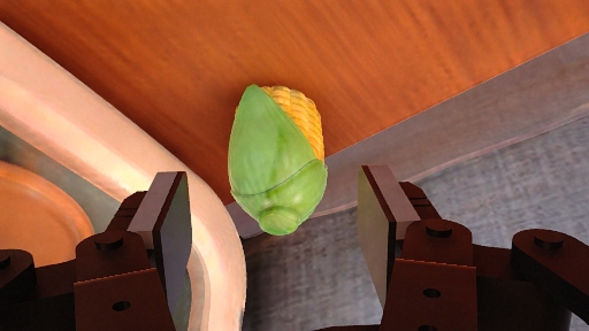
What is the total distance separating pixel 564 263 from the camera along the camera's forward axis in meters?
0.101

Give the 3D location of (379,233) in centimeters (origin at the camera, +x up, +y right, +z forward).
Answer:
(-1.5, 1.8, 13.1)

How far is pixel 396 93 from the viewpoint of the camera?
22.4 cm

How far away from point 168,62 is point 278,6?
0.148 ft

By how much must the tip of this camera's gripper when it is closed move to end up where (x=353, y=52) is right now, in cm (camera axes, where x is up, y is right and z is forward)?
(5.1, 2.5, 5.6)

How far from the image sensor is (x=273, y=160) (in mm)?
196

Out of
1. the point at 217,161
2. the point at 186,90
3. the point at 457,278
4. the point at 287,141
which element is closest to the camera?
the point at 457,278

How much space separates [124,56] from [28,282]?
0.122 meters

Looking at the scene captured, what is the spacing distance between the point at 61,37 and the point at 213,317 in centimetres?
11.4

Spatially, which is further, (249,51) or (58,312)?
(249,51)

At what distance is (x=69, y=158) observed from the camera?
0.666 ft

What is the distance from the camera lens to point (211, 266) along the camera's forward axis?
0.239m

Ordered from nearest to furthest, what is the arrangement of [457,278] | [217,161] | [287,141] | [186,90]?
[457,278], [287,141], [186,90], [217,161]

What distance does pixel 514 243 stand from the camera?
0.109m

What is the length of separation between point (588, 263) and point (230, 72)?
0.144 meters

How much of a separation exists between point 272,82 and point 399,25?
0.049m

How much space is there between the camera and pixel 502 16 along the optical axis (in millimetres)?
199

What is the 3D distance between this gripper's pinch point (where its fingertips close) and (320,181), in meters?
0.053

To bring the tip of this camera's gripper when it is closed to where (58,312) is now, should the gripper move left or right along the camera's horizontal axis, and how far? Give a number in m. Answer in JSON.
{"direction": "left", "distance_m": 0.036}

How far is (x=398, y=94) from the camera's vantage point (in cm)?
22.4

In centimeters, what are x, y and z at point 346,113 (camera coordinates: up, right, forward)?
(2.0, 2.0, 23.1)

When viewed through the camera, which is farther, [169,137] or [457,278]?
[169,137]

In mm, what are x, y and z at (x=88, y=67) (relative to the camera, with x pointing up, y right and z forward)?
(35, -73, 214)

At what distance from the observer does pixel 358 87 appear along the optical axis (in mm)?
222

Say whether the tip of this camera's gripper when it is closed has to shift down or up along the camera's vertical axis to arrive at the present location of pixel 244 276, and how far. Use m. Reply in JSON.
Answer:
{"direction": "down", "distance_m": 0.035}

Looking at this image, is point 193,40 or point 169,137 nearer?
point 193,40
